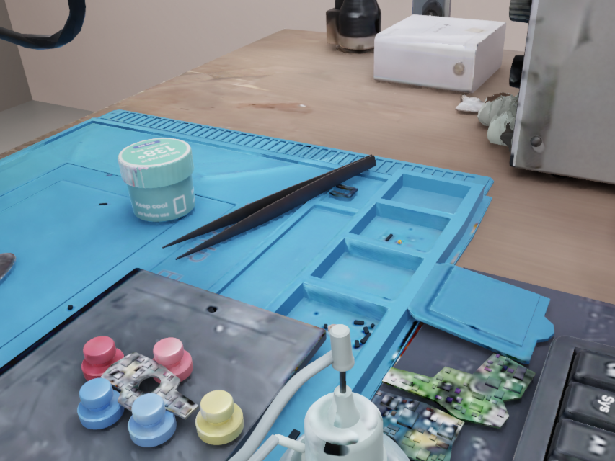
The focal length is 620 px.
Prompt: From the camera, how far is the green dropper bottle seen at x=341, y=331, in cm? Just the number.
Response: 11

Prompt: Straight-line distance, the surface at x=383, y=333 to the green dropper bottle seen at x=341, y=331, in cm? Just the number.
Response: 13

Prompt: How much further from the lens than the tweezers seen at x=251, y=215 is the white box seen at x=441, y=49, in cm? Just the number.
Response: 16

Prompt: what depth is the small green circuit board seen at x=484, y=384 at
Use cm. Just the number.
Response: 22

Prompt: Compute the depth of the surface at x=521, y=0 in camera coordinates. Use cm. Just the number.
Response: 33

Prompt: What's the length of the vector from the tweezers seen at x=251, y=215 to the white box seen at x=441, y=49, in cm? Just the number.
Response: 25

